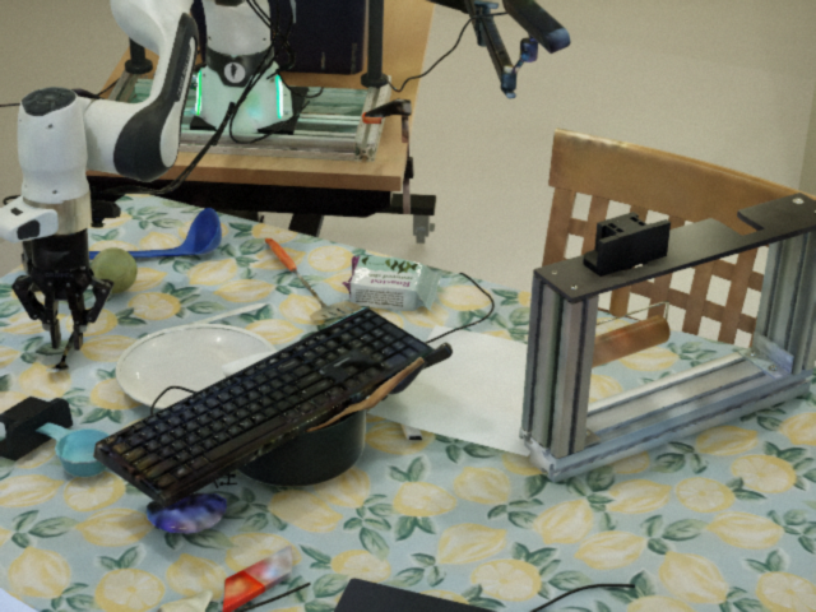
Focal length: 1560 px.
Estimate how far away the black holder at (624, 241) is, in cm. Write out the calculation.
Real size ≈ 10.7 cm
Edge pixels: (584, 254), (670, 228)
Apparent size = √((670 - 584)² + (254 - 228)²) = 90 px
Distance = focal length · real size / apparent size = 1560 · 10.7 / 90 = 185.5 cm
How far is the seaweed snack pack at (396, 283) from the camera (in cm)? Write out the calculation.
Real size ≈ 13.1 cm
Edge pixels: (349, 278), (437, 288)
Apparent size = √((437 - 349)² + (288 - 278)²) = 89 px
Distance = focal length · real size / apparent size = 1560 · 13.1 / 89 = 229.6 cm
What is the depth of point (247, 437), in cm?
182.3
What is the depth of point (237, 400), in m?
1.880
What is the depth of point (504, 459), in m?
1.968
